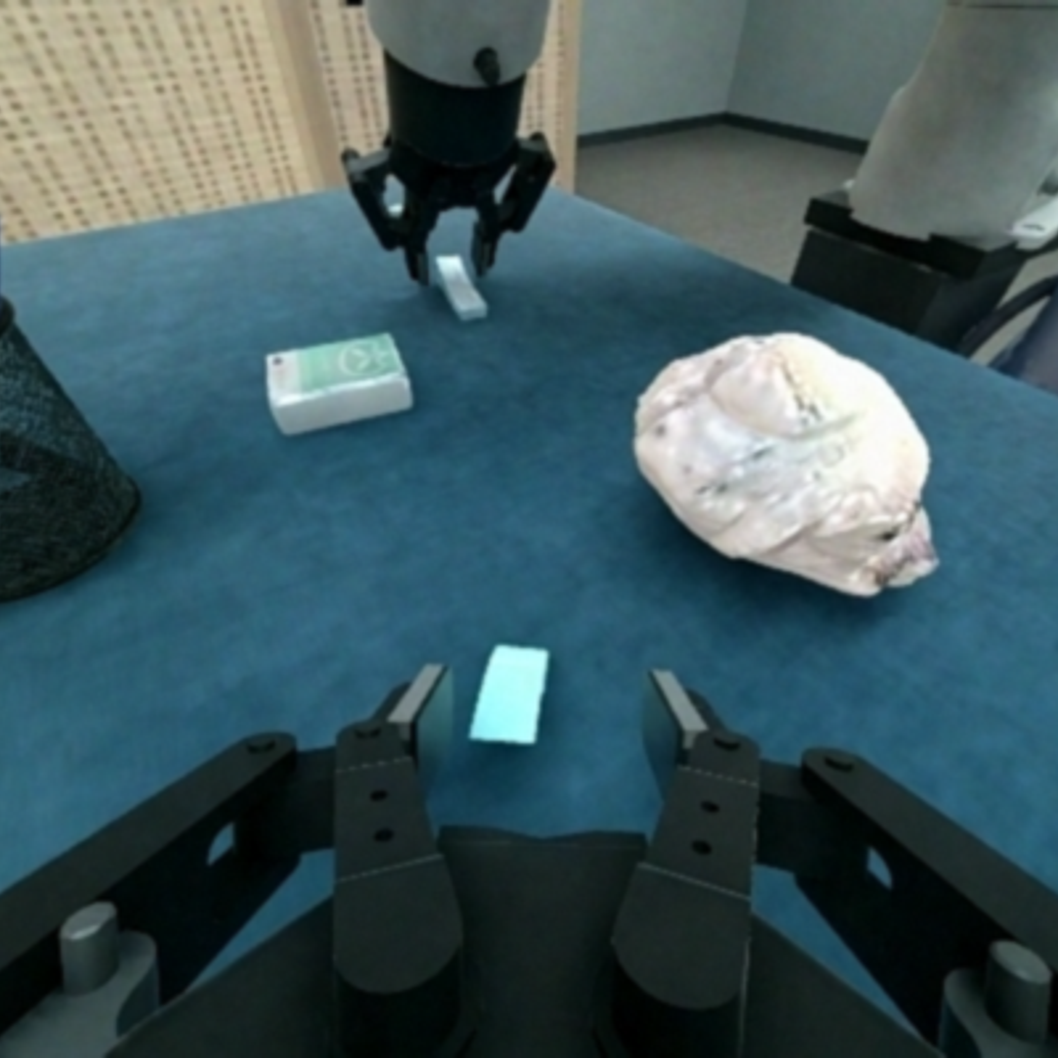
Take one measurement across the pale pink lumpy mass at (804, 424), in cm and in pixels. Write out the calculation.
True size ≈ 7.7 cm
Opposite edges: (762, 563), (829, 347)
Apparent size = √((829 − 762)² + (563 − 347)²) = 226 px
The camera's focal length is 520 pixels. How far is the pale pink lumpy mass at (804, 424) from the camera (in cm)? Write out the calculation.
Distance from the camera = focal length × true size ÷ apparent size = 520 × 7.7 ÷ 226 = 17.7 cm
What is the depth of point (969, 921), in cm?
6.4
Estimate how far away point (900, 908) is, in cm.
7.5
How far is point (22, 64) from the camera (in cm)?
62.6
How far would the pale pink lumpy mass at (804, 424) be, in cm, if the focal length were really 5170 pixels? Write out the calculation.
Distance from the camera = focal length × true size ÷ apparent size = 5170 × 7.7 ÷ 226 = 176.1 cm
